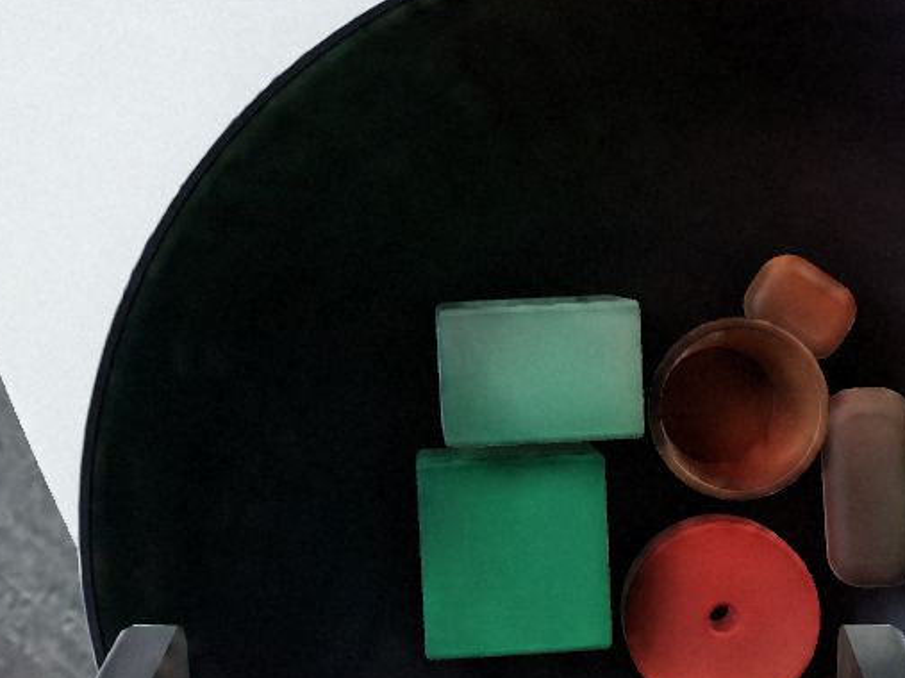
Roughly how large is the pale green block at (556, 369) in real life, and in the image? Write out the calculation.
Actual size ≈ 3.3 cm
Opposite edges: (439, 375), (642, 365)
Size in pixels = sqrt((642 - 439)^2 + (375 - 365)^2) = 203 px
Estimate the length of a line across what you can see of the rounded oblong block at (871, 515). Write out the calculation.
Actual size ≈ 3.4 cm
Opposite edges: (865, 387), (875, 586)
Size in pixels = sqrt((875 - 865)^2 + (586 - 387)^2) = 199 px
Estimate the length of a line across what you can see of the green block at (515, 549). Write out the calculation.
Actual size ≈ 3.1 cm
Opposite edges: (421, 554), (608, 545)
Size in pixels = sqrt((608 - 421)^2 + (554 - 545)^2) = 187 px
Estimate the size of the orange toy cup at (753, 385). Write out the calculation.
Actual size ≈ 4.2 cm
Opposite edges: (688, 484), (828, 274)
Size in pixels = sqrt((828 - 688)^2 + (484 - 274)^2) = 252 px
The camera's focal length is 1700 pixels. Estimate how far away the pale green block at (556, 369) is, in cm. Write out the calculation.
Depth = focal length * actual size / size in pixels = 1700 * 3.3 / 203 = 27.6 cm
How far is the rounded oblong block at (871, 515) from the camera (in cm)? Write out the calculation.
Depth = focal length * actual size / size in pixels = 1700 * 3.4 / 199 = 29.0 cm
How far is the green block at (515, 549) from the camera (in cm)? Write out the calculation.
Depth = focal length * actual size / size in pixels = 1700 * 3.1 / 187 = 28.2 cm
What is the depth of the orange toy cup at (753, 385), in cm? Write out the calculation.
Depth = focal length * actual size / size in pixels = 1700 * 4.2 / 252 = 28.3 cm
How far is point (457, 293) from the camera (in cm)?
30.2
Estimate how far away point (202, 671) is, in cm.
26.9
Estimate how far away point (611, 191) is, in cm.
30.1
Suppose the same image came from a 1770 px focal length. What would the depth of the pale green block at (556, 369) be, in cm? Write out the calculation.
Depth = focal length * actual size / size in pixels = 1770 * 3.3 / 203 = 28.8 cm
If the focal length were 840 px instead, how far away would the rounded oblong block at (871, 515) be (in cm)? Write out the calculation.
Depth = focal length * actual size / size in pixels = 840 * 3.4 / 199 = 14.4 cm
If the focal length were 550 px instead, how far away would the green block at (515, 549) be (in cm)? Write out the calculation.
Depth = focal length * actual size / size in pixels = 550 * 3.1 / 187 = 9.1 cm
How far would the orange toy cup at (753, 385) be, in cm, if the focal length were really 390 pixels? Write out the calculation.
Depth = focal length * actual size / size in pixels = 390 * 4.2 / 252 = 6.5 cm
